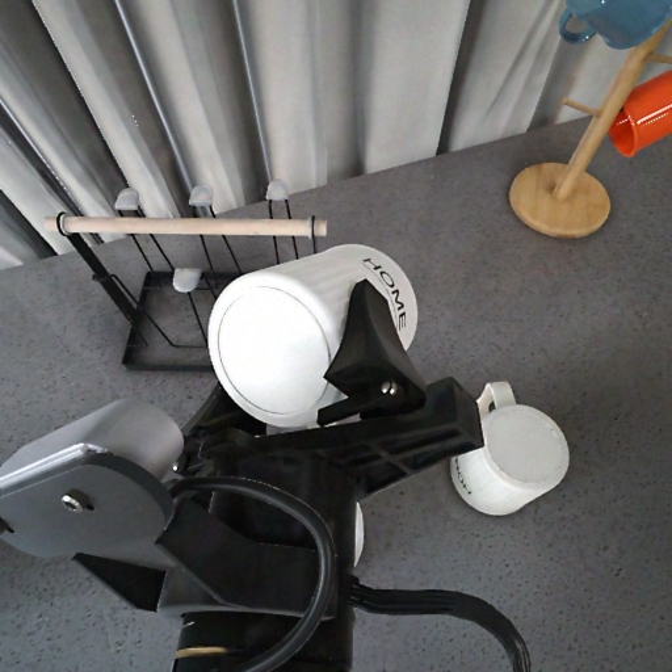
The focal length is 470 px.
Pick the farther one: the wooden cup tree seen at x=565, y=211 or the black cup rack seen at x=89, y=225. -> the wooden cup tree
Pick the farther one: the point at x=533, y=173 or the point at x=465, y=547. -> the point at x=533, y=173
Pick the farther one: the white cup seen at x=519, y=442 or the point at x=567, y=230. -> the point at x=567, y=230
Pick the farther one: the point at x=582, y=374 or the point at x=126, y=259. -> the point at x=126, y=259
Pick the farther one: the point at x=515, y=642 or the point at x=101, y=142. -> the point at x=101, y=142
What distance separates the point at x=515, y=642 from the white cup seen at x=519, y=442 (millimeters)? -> around 275 mm
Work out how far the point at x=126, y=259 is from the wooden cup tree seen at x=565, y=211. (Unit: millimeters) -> around 582 mm
